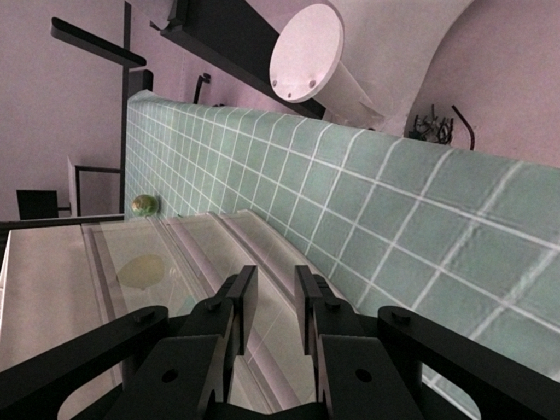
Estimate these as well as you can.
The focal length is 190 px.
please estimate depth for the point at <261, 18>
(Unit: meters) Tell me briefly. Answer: Its depth is about 0.543 m.
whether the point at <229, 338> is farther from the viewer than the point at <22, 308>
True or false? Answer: false
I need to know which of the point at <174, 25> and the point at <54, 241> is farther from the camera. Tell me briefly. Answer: It's the point at <174, 25>.
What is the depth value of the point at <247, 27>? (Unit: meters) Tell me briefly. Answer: The point at <247, 27> sits about 0.528 m away.
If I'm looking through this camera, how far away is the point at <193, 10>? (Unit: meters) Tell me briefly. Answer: The depth is 0.435 m.
